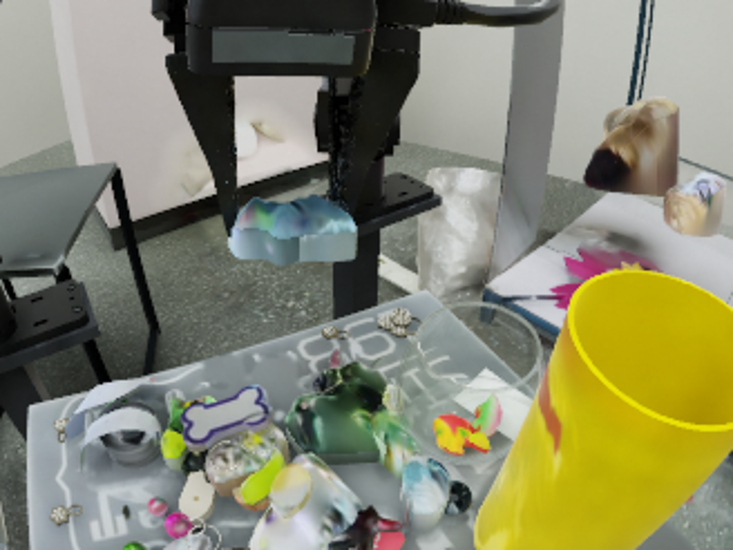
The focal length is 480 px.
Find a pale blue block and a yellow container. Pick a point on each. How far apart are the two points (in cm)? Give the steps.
Pale blue block: at (311, 215), depth ≈ 18.3 cm
Yellow container: at (544, 522), depth ≈ 15.0 cm
Offset in the image plane ≈ 15.1 cm
Depth offset = 18.3 - 15.0 = 3.3 cm
Total distance = √(offset in the image plane² + depth offset²) = √(15.1² + 3.3²) = 15.5 cm
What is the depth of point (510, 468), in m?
0.179
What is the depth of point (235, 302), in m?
1.022
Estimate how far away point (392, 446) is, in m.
0.249
